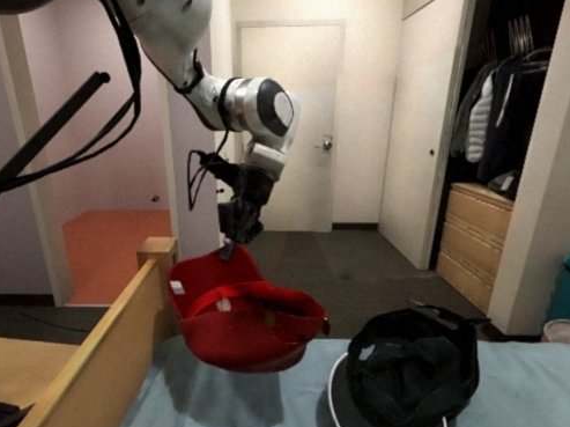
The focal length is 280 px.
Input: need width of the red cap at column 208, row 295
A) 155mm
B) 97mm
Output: A
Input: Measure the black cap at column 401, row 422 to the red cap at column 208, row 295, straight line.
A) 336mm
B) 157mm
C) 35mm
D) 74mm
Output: A
